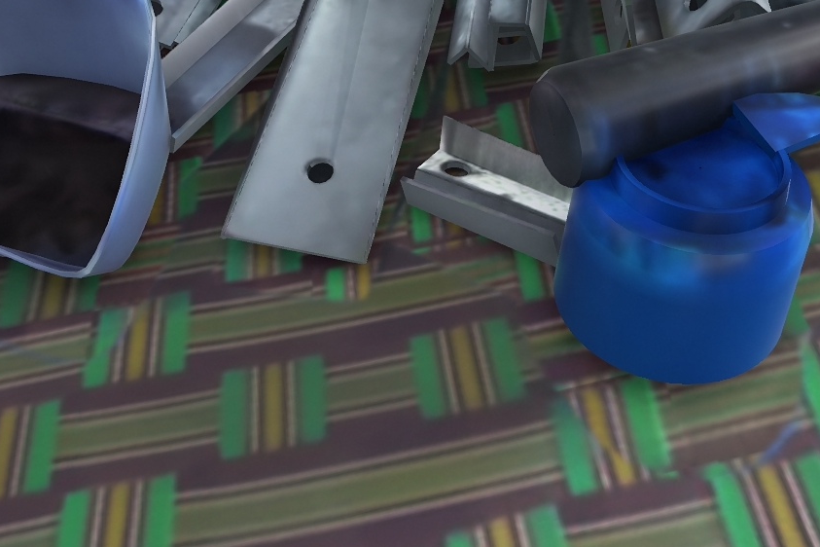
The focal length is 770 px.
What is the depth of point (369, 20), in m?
0.295
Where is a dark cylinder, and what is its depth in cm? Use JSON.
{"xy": [799, 43], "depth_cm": 21.9}
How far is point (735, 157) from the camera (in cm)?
21.0
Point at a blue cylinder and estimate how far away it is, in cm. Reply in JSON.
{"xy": [699, 251], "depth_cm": 19.0}
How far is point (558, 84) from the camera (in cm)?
20.2
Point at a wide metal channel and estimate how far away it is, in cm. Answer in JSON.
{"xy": [370, 65], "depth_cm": 28.7}
